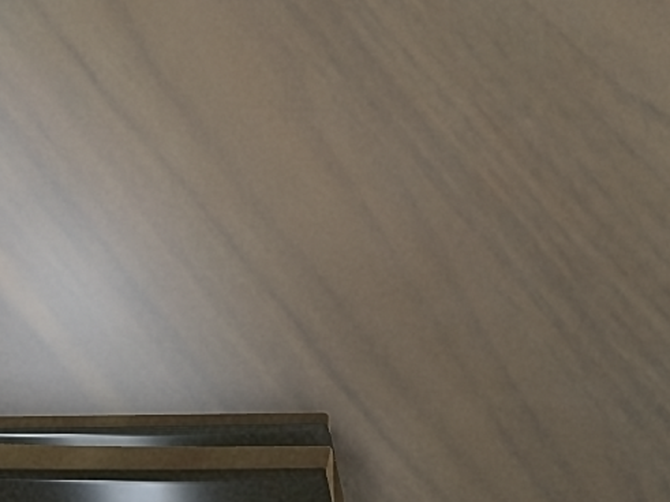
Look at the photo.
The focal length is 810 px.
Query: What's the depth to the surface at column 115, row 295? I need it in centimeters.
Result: around 19.5cm
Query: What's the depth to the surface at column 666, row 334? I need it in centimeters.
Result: around 21.6cm
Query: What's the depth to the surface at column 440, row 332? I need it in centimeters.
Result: around 20.7cm
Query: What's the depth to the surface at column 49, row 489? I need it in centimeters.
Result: around 13.6cm
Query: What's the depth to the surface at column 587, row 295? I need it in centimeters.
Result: around 21.4cm
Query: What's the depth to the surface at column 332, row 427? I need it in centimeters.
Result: around 20.1cm
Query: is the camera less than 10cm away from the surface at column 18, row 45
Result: no
